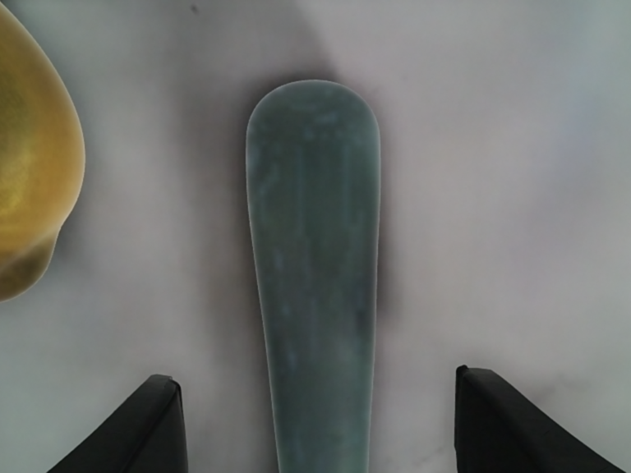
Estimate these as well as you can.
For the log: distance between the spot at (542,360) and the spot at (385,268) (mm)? ~40 mm
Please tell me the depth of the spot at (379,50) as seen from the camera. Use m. ~0.12 m
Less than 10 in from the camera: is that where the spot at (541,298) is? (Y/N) Y
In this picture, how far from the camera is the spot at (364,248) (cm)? ~12 cm
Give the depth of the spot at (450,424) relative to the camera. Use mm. ~142 mm
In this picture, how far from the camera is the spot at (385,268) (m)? ~0.13 m
